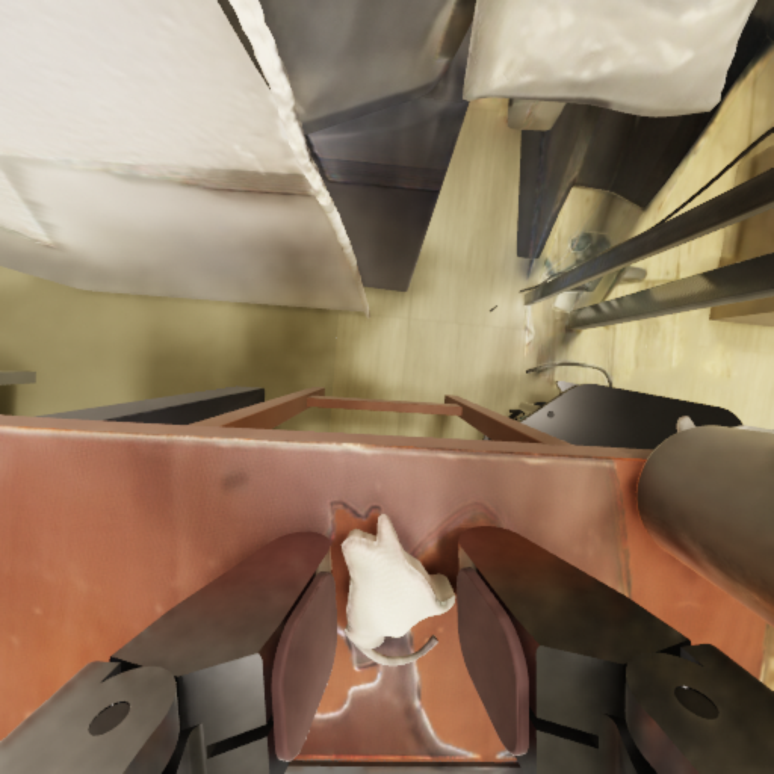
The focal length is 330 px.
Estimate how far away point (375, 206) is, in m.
0.390
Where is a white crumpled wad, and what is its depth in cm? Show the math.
Pixel: (392, 609)
Edges: (345, 633), (420, 562)
Size in the image = sqrt((420 - 345)^2 + (633 - 562)^2) = 103 px
True size ≈ 3.1 cm
Distance from the camera = focal length * true size / size in the image = 330 * 3.1 / 103 = 9.9 cm
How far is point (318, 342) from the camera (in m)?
0.842
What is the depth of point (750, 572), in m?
0.077
